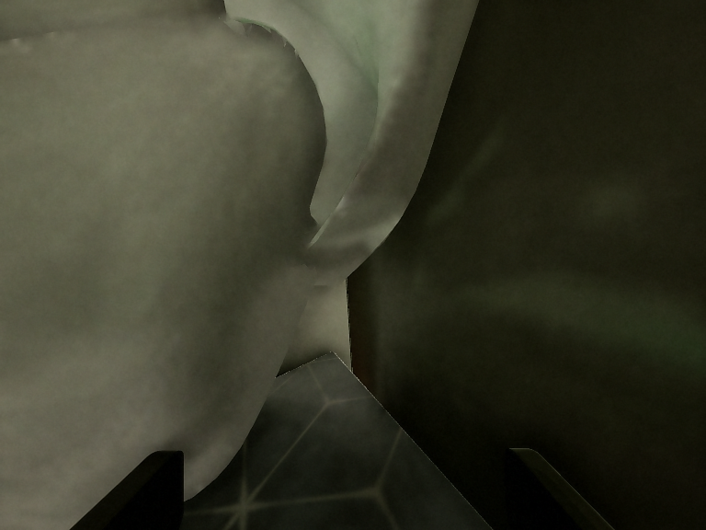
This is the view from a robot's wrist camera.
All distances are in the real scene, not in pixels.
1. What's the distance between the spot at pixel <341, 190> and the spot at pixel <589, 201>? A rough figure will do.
6 centimeters
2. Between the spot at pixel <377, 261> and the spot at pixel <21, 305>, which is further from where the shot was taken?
The spot at pixel <377, 261>
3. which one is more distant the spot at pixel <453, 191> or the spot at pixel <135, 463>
The spot at pixel <453, 191>
